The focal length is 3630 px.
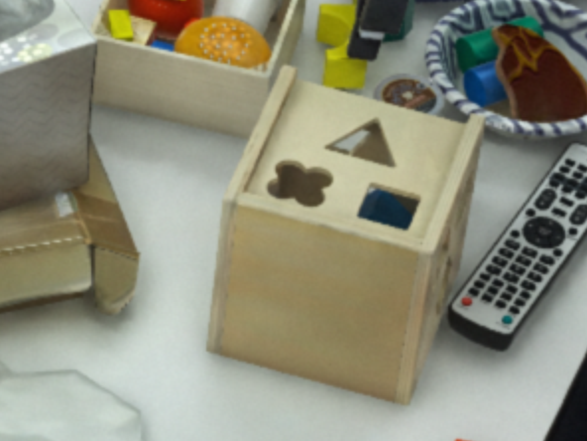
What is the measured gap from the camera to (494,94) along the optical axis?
8.462 feet

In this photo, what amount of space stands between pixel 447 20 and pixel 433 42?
2.7 cm

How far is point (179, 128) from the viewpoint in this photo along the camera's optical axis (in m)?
2.561

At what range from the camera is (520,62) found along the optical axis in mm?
2576

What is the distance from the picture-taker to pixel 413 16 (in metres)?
2.652

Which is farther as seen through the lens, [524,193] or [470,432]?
[524,193]

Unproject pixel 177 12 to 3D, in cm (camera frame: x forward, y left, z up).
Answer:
(258.9, 8.3, 14.8)

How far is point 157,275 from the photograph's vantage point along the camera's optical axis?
8.049ft

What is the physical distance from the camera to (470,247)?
2.502 meters

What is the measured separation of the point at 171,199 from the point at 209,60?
10.1cm

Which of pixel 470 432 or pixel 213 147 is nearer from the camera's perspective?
pixel 470 432

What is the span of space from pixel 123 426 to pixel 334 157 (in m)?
0.221

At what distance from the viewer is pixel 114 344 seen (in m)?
2.402

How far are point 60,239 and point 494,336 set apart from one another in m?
0.296

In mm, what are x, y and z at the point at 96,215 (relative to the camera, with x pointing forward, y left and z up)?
(2428, 132, 3)

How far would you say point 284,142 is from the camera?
2.368 metres
